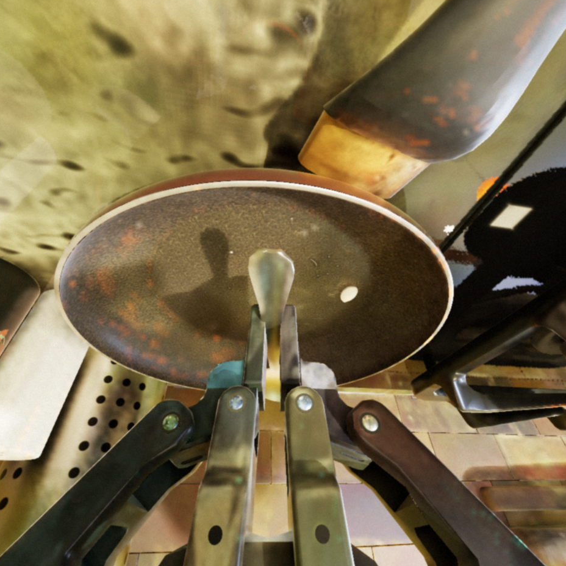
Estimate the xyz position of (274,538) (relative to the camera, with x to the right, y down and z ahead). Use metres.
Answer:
(-0.002, 0.059, 0.064)

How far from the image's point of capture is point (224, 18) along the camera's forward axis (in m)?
0.083

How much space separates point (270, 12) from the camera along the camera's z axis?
82 millimetres

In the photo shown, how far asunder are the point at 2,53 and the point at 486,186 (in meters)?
0.191

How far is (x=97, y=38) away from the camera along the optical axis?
0.280 ft

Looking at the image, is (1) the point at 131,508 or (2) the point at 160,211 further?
(2) the point at 160,211

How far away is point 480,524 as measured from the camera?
64 millimetres

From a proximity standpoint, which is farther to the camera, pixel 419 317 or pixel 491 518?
pixel 419 317

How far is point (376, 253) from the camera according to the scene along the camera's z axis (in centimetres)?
15.1

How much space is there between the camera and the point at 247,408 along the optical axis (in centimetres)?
8.2

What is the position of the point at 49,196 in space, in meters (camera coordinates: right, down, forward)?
(-0.109, -0.040, 0.127)

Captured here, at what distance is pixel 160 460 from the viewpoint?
74 mm

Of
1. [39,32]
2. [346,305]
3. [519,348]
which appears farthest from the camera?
[519,348]

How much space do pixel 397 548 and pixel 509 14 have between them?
0.388m

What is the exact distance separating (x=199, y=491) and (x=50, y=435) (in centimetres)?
18.8

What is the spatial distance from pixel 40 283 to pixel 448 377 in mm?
304

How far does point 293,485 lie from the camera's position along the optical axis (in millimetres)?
66
